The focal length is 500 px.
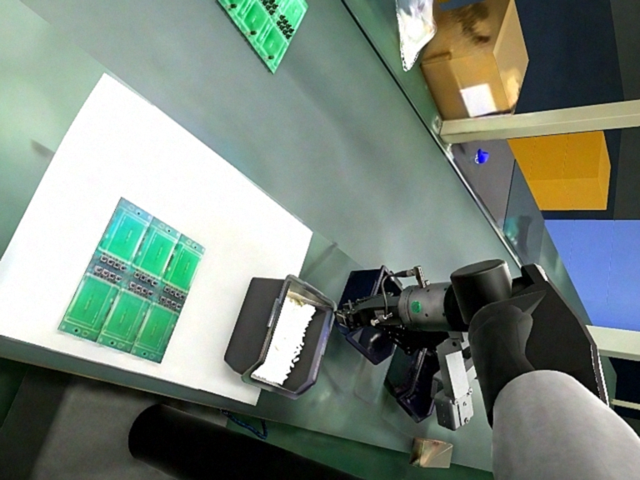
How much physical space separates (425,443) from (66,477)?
2.564 feet

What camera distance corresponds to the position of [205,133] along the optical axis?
0.668m

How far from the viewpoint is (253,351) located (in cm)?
66.8

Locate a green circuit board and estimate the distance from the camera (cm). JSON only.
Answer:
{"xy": [162, 301], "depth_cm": 60.4}

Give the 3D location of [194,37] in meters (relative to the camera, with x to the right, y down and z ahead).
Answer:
(-0.164, -0.265, 0.649)

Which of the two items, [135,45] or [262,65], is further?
[262,65]

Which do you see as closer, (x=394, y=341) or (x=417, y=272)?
(x=417, y=272)

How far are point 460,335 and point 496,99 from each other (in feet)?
2.526

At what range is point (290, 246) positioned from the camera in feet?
2.625

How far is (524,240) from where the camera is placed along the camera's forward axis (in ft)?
6.198

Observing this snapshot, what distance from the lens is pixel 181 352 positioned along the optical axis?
638 millimetres

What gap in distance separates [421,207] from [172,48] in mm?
737

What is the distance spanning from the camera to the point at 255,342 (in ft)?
2.207

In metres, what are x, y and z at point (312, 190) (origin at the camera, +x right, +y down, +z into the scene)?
(-0.012, -0.086, 0.858)

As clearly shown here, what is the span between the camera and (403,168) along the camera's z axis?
1.122m

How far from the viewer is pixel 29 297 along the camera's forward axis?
0.490m

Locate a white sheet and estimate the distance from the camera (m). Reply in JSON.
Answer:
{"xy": [132, 137], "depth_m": 0.574}

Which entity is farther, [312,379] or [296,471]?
[296,471]

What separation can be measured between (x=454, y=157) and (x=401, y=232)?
33.8 centimetres

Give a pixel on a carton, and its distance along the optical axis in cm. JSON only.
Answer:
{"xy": [472, 49], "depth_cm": 109.0}
